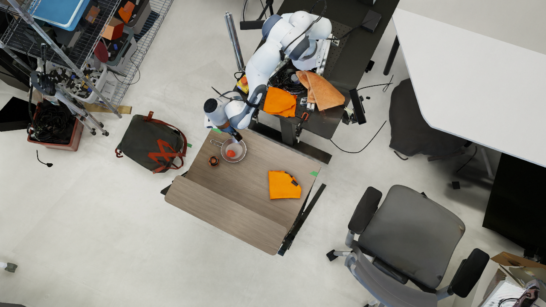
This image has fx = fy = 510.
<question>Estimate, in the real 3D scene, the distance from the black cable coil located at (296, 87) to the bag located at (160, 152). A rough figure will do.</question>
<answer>Taking depth into account, the black cable coil located at (296, 87) and the bag located at (160, 152) are 1.1m apart.</answer>
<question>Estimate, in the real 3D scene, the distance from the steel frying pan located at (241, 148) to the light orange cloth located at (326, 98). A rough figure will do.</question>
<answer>Taking depth into account, the steel frying pan located at (241, 148) and the light orange cloth located at (326, 98) are 0.5m apart.</answer>
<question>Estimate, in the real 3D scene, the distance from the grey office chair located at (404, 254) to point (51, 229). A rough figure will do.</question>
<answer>Taking depth into account, the grey office chair located at (404, 254) and point (51, 229) are 2.3m apart.</answer>
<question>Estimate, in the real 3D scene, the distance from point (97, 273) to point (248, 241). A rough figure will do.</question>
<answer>Taking depth into account, point (97, 273) and point (248, 241) are 1.4m apart.</answer>
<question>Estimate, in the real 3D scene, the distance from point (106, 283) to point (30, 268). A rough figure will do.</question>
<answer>Taking depth into account, point (106, 283) and point (30, 268) are 0.5m apart.</answer>
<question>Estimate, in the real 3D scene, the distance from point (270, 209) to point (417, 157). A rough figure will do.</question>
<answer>Taking depth into account, point (270, 209) and point (417, 157) are 1.2m apart.</answer>
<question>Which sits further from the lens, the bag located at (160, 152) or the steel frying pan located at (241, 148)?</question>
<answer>In this photo, of the steel frying pan located at (241, 148) and the bag located at (160, 152), the more distant one is the bag.</answer>
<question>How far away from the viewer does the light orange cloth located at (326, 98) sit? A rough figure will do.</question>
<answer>The camera depth at the light orange cloth located at (326, 98) is 2.7m.</answer>
